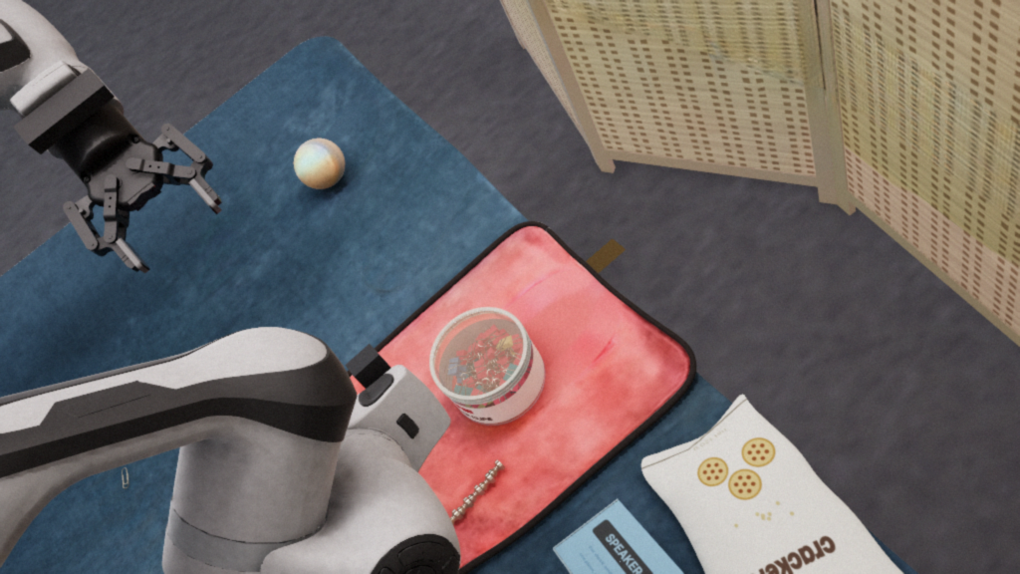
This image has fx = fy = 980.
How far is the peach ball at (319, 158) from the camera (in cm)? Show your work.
Actual size ≈ 6.4 cm
Edge pixels: (319, 138), (319, 189)
Apparent size = 189 - 138 = 51 px
Depth = focal length * actual size / apparent size = 980 * 6.4 / 51 = 123.0 cm
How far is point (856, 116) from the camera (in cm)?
160.9
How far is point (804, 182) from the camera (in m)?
1.887
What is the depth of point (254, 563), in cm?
58.3
